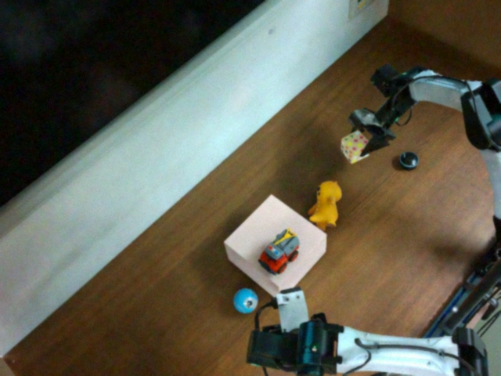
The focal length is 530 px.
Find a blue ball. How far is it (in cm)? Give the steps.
Location: (248, 299)
Edge pixels: (236, 292), (254, 309)
Apparent span = √((254 − 236)² + (309 − 292)²) = 25 px
Physical span ≈ 5.9 cm
Distance from the camera = focal length × physical span / apparent span = 530 × 5.9 / 25 = 125.1 cm
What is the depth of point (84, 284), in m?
1.414
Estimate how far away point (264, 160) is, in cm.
157.3
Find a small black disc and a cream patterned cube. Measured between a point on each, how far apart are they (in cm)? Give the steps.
Small black disc: at (409, 164), depth ≈ 148.7 cm
Cream patterned cube: at (350, 146), depth ≈ 142.2 cm
Gap in the image plane ≈ 18.4 cm
Depth gap = 148.7 − 142.2 = 6.5 cm
Total distance = √(gap in the image plane² + depth gap²) = √(18.4² + 6.5²) = 19.5 cm
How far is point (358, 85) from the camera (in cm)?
169.5
